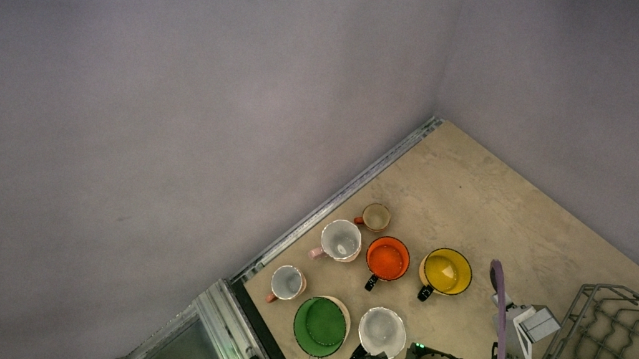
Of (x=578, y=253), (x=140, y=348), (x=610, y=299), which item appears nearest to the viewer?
(x=610, y=299)

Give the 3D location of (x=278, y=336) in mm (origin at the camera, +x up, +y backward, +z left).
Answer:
(-359, -626, 93)

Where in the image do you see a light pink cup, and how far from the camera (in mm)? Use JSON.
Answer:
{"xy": [334, 244], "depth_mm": 672}

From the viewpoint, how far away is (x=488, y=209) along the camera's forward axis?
65.3 centimetres

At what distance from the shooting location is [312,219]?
29.44 inches

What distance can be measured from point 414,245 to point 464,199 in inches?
6.71

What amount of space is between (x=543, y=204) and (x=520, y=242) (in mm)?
111

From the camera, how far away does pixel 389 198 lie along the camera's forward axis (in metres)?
0.704

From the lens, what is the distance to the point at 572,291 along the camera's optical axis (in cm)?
56.4

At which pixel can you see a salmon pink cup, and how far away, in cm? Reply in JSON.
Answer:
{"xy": [294, 278], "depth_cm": 66.1}

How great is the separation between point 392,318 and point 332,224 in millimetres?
234

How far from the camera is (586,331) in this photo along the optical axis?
0.529 m

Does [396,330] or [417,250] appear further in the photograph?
[417,250]

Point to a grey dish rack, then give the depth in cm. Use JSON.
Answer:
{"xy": [603, 285], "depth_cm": 48.1}

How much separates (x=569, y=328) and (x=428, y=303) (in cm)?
26.3

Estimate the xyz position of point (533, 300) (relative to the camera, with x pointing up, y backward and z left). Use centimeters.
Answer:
(-25.2, -56.9, -44.3)

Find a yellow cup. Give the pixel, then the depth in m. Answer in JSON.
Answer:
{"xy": [445, 268], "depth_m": 0.612}

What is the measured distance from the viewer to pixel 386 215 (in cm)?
65.6

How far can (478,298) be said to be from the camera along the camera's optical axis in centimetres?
58.8

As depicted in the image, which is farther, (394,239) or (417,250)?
(417,250)

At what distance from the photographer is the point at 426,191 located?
0.695 m

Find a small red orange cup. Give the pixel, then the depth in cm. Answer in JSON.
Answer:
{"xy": [372, 218], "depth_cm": 68.4}
